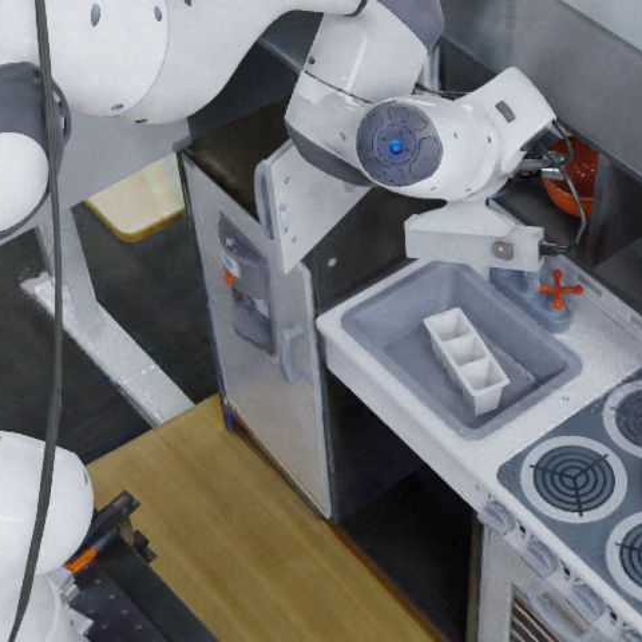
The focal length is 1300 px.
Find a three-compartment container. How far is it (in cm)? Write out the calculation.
Location: (450, 331)
Edge pixels: (437, 314), (497, 406)
Size in pixels = √((497 - 437)² + (406 - 314)²) = 110 px
True size ≈ 13.8 cm
Distance = focal length × true size / size in pixels = 1300 × 13.8 / 110 = 163.1 cm
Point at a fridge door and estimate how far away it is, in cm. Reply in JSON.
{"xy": [241, 269], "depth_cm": 163.5}
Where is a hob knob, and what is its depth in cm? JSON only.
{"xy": [583, 598], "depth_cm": 138.2}
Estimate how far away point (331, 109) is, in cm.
108.8
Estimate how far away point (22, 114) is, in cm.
78.5
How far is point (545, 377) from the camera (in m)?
1.59
